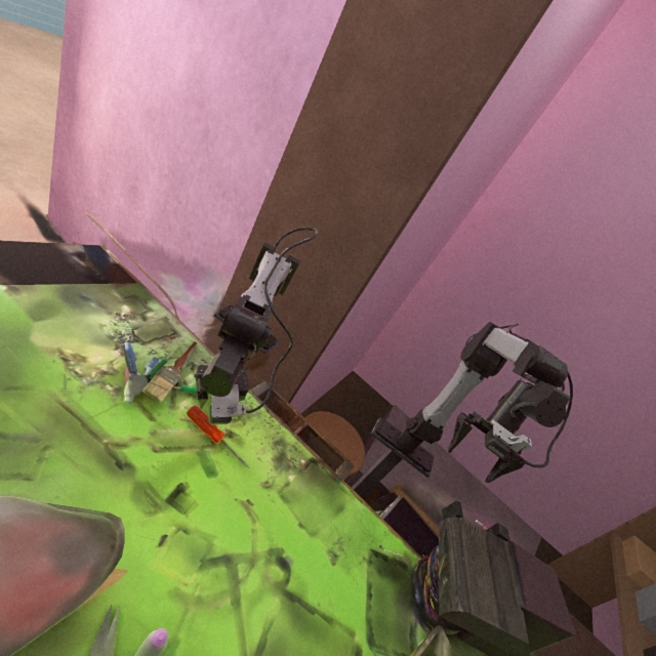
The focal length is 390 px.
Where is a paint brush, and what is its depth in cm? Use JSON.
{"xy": [160, 393], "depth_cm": 92.1}
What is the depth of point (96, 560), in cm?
58.4
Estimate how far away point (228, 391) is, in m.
0.71
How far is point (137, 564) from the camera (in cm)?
68.5
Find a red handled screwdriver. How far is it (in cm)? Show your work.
Pixel: (212, 432)
Edge pixels: (189, 408), (249, 468)
Apparent size = √((249 − 189)² + (468 − 408)²) = 85 px
Physical size ≈ 19.8 cm
Depth = focal length × physical size / apparent size = 390 × 19.8 / 85 = 90.8 cm
